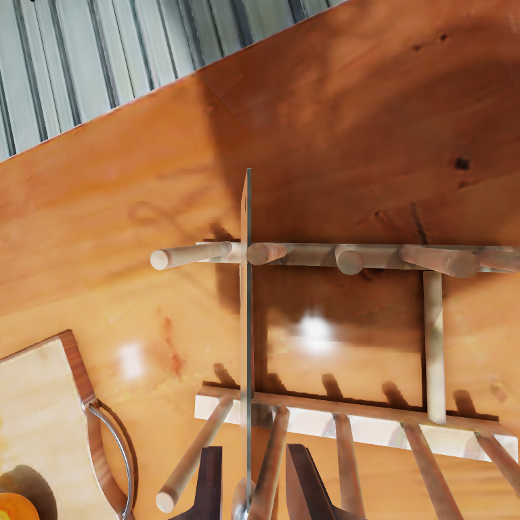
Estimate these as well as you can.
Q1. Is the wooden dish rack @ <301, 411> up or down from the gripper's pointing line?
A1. Down.

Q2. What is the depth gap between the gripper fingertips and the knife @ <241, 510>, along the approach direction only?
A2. 1.6 inches.

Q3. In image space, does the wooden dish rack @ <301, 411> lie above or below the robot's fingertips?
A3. Above.

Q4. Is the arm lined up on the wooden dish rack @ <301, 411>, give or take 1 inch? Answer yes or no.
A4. No.

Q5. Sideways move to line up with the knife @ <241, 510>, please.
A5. Left by 0.1 inches.

